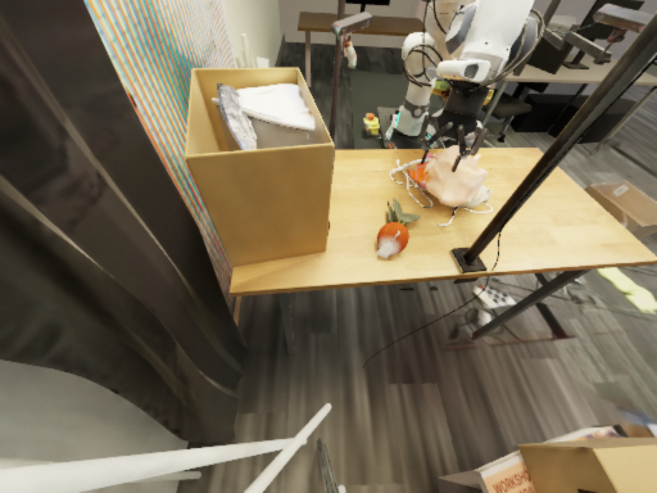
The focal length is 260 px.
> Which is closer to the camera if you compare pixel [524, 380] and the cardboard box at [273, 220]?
The cardboard box at [273, 220]
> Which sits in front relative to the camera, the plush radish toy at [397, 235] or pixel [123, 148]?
Pixel [123, 148]
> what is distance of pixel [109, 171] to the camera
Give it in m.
0.483 meters
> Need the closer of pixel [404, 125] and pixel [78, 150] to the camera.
Pixel [78, 150]
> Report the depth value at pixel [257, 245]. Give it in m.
0.607 meters
